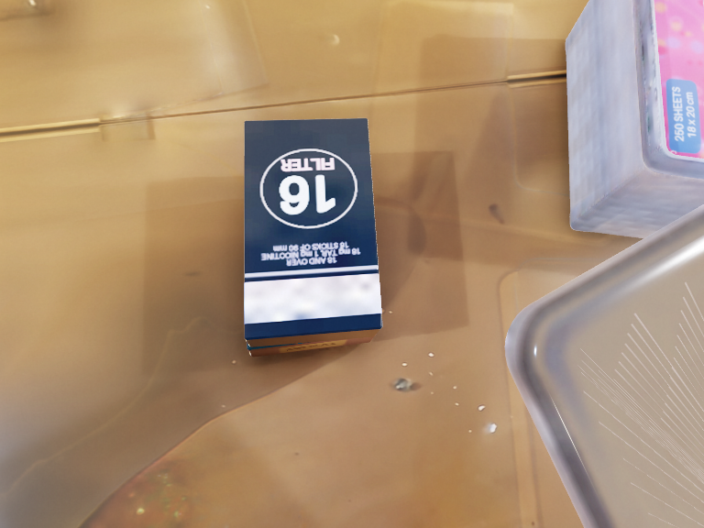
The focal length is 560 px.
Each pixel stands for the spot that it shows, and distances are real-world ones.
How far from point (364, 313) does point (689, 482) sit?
0.432 ft

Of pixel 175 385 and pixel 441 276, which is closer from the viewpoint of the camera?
pixel 175 385

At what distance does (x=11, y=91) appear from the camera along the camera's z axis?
0.956 ft

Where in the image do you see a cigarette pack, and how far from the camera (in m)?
(295, 281), 0.224 m

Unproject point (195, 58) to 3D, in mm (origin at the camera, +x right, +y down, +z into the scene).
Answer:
(-87, -114, 308)

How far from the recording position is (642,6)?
0.24 metres

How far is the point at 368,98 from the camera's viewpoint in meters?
0.31

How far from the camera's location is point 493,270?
0.29 metres

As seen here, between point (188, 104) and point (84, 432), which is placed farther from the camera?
point (188, 104)

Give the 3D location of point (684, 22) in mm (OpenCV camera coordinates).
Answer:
(151, -110, 252)

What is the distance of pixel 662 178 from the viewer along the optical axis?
0.755ft

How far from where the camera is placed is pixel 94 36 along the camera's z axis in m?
0.31

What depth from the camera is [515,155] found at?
309mm

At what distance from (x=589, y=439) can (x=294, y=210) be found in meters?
0.15

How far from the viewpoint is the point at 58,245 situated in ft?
0.89

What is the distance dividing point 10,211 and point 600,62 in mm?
303

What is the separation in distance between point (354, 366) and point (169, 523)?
105 mm

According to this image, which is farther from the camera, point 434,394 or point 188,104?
point 188,104
